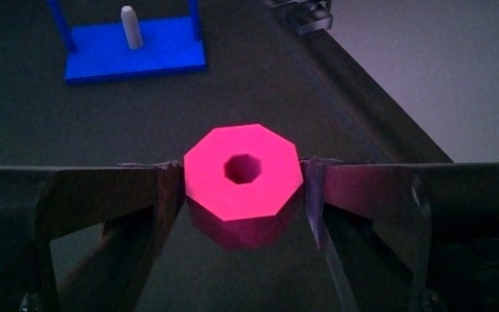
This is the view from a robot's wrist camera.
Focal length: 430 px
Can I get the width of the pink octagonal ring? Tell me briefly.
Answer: roughly 3.4 cm
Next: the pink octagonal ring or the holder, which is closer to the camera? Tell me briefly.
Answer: The pink octagonal ring, I think.
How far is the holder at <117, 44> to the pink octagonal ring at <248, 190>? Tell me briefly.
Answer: Around 16.6 cm.
